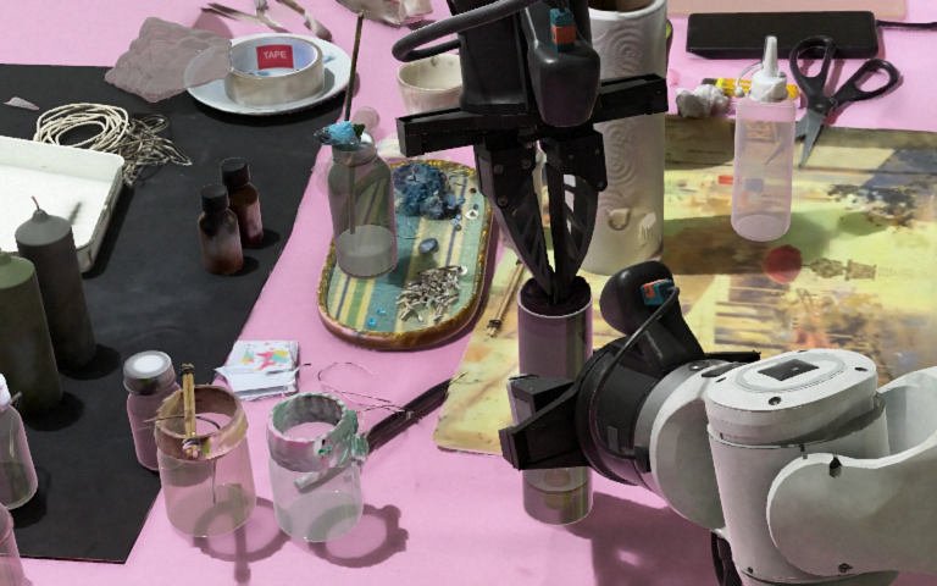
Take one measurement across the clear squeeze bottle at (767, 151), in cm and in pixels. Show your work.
Actual span ≈ 4.2 cm
Opposite edges: (734, 150), (793, 152)
Span in pixels = √((793 − 734)² + (152 − 150)²) = 59 px
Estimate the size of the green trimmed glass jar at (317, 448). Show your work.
Actual span ≈ 8.8 cm
Opposite edges: (317, 392), (317, 541)
Span in pixels = 541 − 392 = 149 px
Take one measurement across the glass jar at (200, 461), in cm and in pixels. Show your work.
Actual span ≈ 5.3 cm
Opposite edges: (159, 472), (248, 450)
Span in pixels = √((248 − 159)² + (472 − 450)²) = 92 px
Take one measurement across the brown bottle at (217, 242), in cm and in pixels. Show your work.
Actual span ≈ 2.8 cm
Opposite edges: (201, 245), (240, 239)
Span in pixels = √((240 − 201)² + (245 − 239)²) = 39 px
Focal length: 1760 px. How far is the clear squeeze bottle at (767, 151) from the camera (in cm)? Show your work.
Depth = focal length × actual span ÷ span in pixels = 1760 × 4.2 ÷ 59 = 125.3 cm
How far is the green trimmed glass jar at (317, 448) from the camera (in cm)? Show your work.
Depth = focal length × actual span ÷ span in pixels = 1760 × 8.8 ÷ 149 = 103.9 cm
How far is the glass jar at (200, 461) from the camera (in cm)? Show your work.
Depth = focal length × actual span ÷ span in pixels = 1760 × 5.3 ÷ 92 = 101.4 cm
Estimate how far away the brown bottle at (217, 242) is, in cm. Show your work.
Depth = focal length × actual span ÷ span in pixels = 1760 × 2.8 ÷ 39 = 126.4 cm
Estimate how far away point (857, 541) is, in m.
0.721
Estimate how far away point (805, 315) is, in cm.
121.4
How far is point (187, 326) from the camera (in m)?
1.235
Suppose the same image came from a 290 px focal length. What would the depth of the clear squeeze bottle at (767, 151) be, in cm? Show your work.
Depth = focal length × actual span ÷ span in pixels = 290 × 4.2 ÷ 59 = 20.6 cm
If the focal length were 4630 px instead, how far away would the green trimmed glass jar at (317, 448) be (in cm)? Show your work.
Depth = focal length × actual span ÷ span in pixels = 4630 × 8.8 ÷ 149 = 273.4 cm
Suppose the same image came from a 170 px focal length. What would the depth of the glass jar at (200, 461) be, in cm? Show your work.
Depth = focal length × actual span ÷ span in pixels = 170 × 5.3 ÷ 92 = 9.8 cm
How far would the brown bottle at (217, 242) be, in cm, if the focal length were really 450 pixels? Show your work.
Depth = focal length × actual span ÷ span in pixels = 450 × 2.8 ÷ 39 = 32.3 cm
